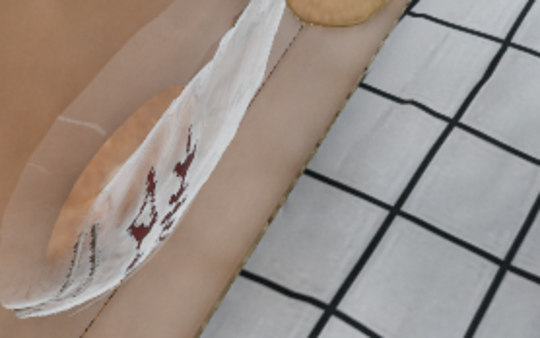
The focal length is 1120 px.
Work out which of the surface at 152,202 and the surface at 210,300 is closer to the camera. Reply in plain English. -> Of the surface at 152,202 and the surface at 210,300, nearest the camera position is the surface at 152,202.
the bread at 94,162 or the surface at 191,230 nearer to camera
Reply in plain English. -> Out of the bread at 94,162 and the surface at 191,230, closest to the camera is the bread at 94,162.
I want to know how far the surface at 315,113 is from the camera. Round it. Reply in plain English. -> Seen from the camera, the surface at 315,113 lies at a depth of 37 cm.
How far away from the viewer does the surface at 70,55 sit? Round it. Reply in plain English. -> The estimated depth of the surface at 70,55 from the camera is 18 cm.
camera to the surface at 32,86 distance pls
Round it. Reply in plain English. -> From where the picture was taken, the surface at 32,86 is about 18 cm away.
